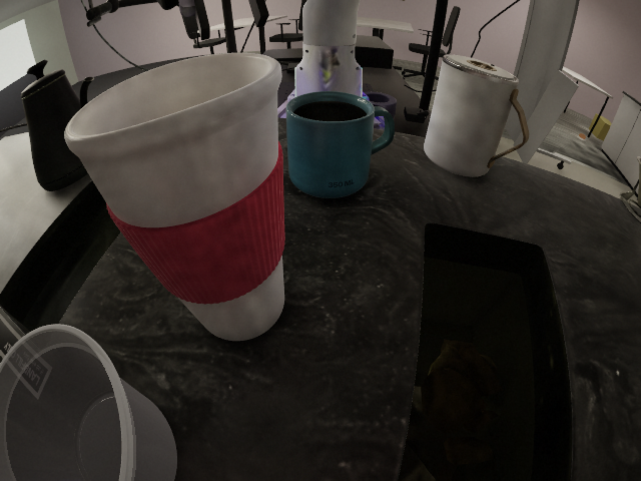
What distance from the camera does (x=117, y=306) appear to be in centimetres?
20.1

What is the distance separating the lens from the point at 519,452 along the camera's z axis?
0.25 m

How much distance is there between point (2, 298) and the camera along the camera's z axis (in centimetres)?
19.6

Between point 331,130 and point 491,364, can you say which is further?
point 491,364

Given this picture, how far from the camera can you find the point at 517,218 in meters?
0.27

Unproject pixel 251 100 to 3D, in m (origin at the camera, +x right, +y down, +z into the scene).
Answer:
(-0.021, -0.042, 0.079)

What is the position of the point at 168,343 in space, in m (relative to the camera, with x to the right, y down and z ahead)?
(-0.111, 0.075, 0.184)

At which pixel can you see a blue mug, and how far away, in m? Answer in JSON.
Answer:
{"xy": [335, 164], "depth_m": 0.250}

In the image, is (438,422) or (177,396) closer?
(177,396)

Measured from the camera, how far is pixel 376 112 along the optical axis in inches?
10.11

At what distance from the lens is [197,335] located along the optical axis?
19.0 cm

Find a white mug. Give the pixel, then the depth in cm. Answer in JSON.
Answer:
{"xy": [461, 137], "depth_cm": 28.7}

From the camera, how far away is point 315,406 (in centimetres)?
16.0

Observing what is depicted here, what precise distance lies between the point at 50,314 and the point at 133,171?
50.2 centimetres

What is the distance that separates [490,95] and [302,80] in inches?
16.67

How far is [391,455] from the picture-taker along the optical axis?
0.451ft

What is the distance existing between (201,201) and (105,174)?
35mm

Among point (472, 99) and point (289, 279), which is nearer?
point (289, 279)

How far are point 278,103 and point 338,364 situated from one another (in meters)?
0.72
